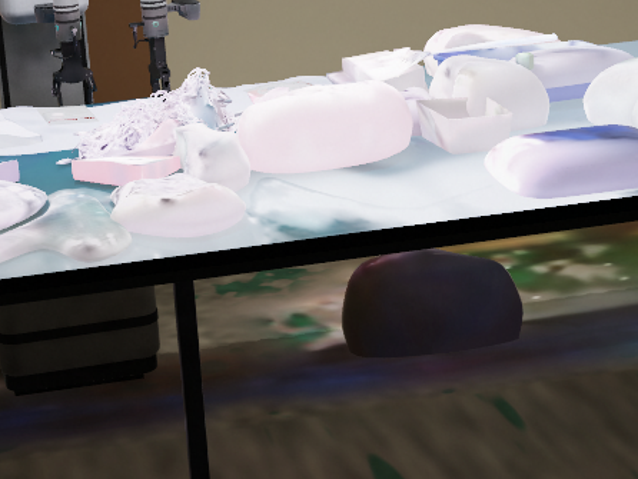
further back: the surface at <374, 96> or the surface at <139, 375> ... the surface at <139, 375>
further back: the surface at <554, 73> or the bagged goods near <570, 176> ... the surface at <554, 73>
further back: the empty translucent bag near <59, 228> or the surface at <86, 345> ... the surface at <86, 345>
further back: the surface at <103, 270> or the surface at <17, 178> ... the surface at <17, 178>
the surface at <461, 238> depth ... 3.7 meters
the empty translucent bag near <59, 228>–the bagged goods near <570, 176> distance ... 0.9 meters
